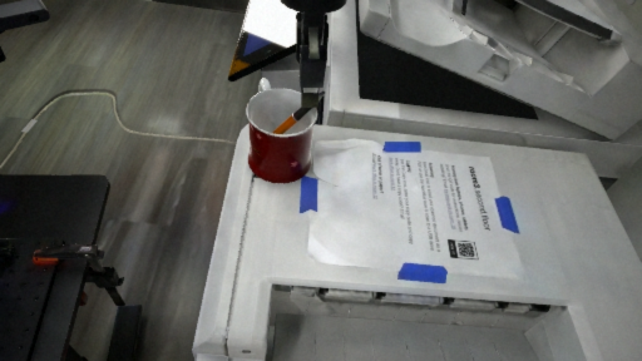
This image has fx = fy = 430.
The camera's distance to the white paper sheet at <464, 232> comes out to fifty-eight centimetres.
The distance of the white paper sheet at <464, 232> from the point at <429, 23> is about thirty-one centimetres.
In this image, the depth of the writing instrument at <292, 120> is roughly fifty-seven centimetres.
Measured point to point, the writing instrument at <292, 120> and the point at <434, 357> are thirty-five centimetres apart.
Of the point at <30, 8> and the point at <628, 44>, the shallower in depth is the point at <628, 44>.
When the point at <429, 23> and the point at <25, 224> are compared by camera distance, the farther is the point at <25, 224>.
